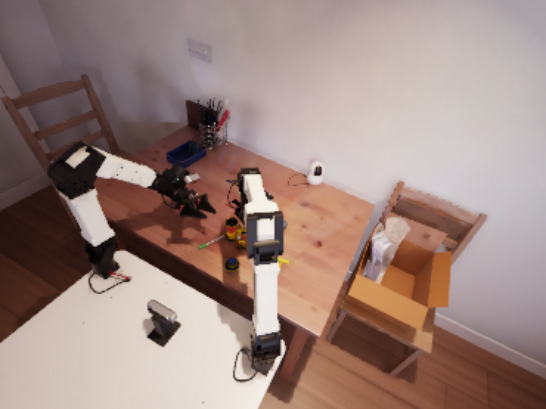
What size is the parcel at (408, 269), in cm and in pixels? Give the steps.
Real size ≈ 47.6 cm
Endpoints: (388, 321), (425, 226)
Size in the image = √((425 - 388)² + (321 - 226)²) = 102 px
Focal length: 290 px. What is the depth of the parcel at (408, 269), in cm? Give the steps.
Distance = focal length · real size / size in the image = 290 · 47.6 / 102 = 135.3 cm
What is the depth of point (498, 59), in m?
0.946
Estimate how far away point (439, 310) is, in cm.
175.5
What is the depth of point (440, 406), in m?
1.496
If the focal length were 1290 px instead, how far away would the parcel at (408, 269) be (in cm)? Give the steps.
Distance = focal length · real size / size in the image = 1290 · 47.6 / 102 = 602.0 cm
